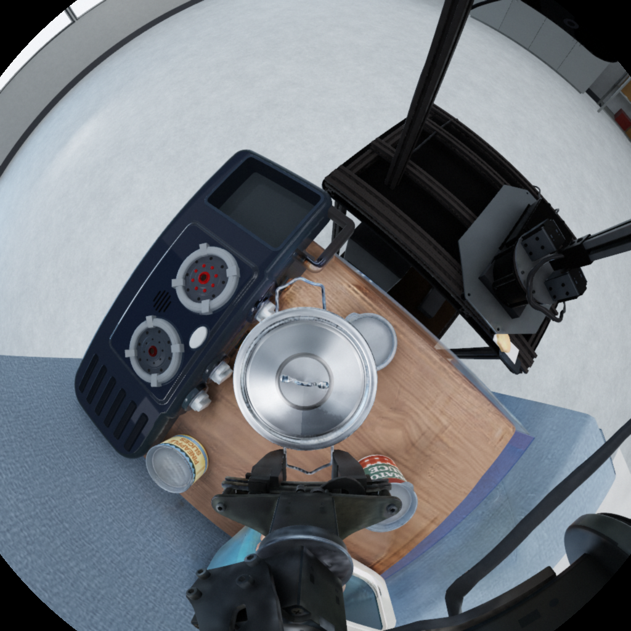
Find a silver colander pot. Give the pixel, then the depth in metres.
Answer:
[285, 285], 0.193 metres

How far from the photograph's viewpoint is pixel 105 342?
0.295 metres

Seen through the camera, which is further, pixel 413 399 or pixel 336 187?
pixel 336 187

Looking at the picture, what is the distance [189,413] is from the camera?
1.057 ft

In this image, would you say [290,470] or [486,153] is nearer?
[290,470]

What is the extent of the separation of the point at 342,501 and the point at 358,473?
0.077ft

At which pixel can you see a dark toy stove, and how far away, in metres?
(223, 246), 0.305 metres

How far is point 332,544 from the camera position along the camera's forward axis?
0.073m

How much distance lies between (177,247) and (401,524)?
0.417 meters

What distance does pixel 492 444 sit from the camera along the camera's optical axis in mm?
306

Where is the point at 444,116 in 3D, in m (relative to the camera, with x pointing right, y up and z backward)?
(0.270, 0.416, -0.419)

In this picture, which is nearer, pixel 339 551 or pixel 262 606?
pixel 262 606

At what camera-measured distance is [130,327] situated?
0.966 ft

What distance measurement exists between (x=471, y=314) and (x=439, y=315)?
0.546 meters

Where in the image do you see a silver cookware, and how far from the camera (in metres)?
(288, 390), 0.179 metres

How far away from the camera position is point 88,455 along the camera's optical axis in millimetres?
243

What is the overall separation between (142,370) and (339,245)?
28.5cm

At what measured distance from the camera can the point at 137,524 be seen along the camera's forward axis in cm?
21.4

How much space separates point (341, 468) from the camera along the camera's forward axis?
0.145 meters

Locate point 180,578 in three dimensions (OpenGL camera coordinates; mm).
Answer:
(-158, -307, -182)
